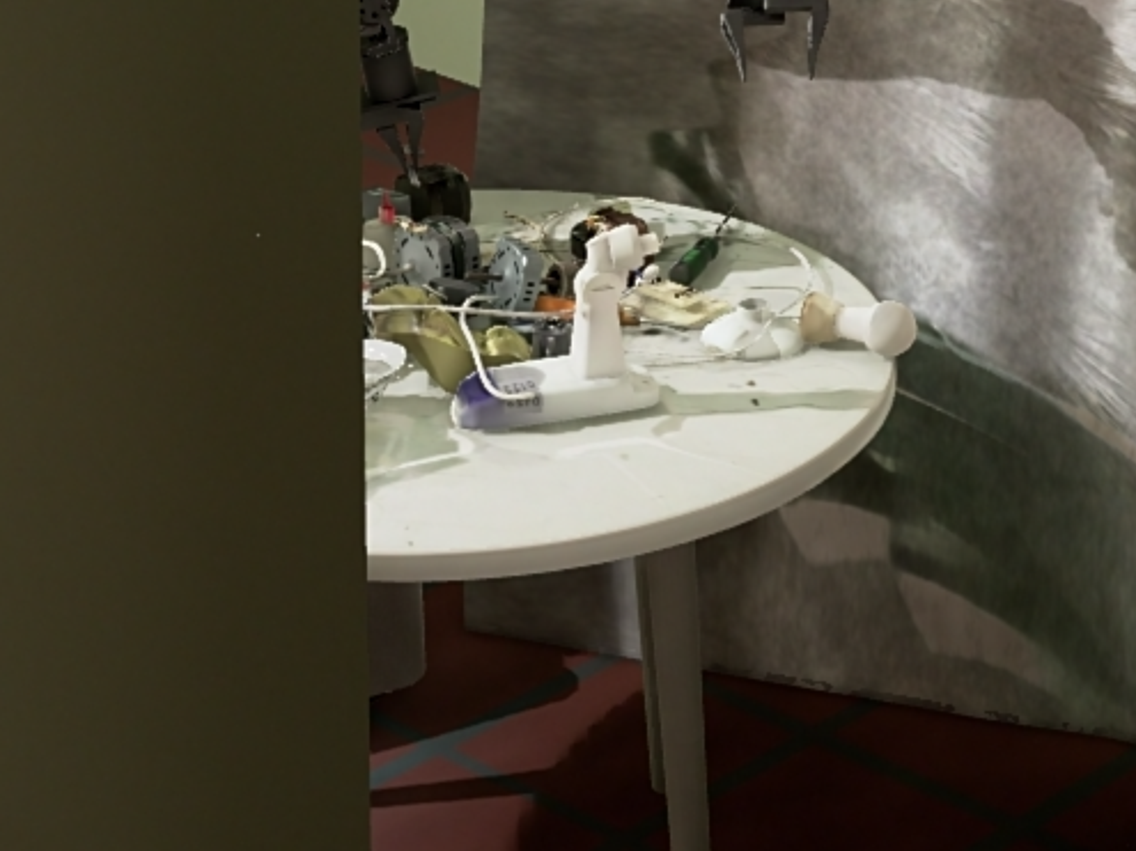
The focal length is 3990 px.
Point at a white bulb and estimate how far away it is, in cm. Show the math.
Location: (818, 319)
Opposite edges: (798, 316), (915, 331)
Apparent span = √((915 - 798)² + (331 - 316)²) = 118 px
Physical span ≈ 13.0 cm
Depth = focal length × physical span / apparent span = 3990 × 13.0 / 118 = 439.6 cm
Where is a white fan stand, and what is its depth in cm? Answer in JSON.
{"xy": [600, 280], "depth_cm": 416.3}
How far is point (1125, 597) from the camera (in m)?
4.879
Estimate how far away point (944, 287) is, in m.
4.813
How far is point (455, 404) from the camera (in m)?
4.190
